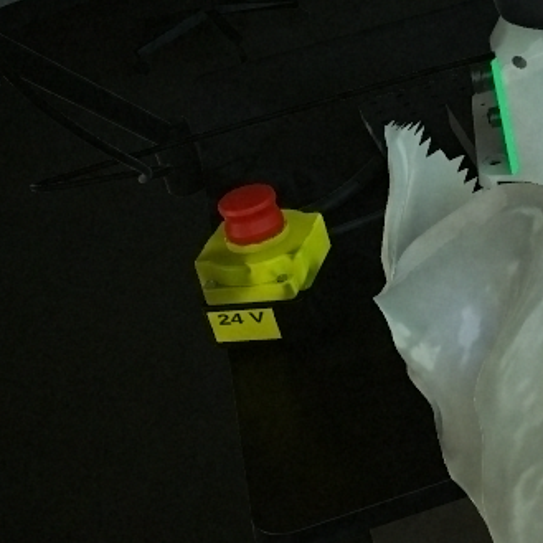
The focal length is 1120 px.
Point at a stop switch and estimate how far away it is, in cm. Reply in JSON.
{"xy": [248, 256], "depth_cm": 69.4}
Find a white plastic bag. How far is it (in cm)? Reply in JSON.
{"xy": [528, 401], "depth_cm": 29.7}
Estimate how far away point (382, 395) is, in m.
0.643
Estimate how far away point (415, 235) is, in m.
0.362
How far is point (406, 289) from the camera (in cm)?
35.6
